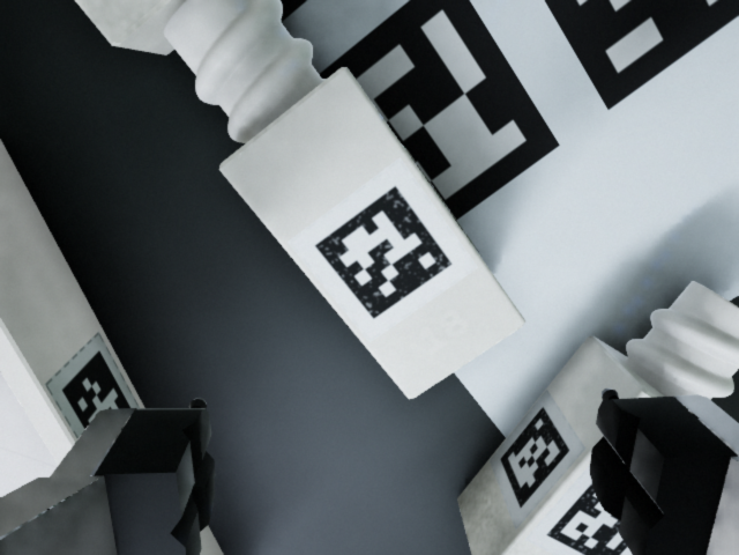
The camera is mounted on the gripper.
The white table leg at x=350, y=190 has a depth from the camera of 10.6 cm.
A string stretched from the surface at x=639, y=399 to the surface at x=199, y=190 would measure 10.3 cm.
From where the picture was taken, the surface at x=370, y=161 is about 10.5 cm away.
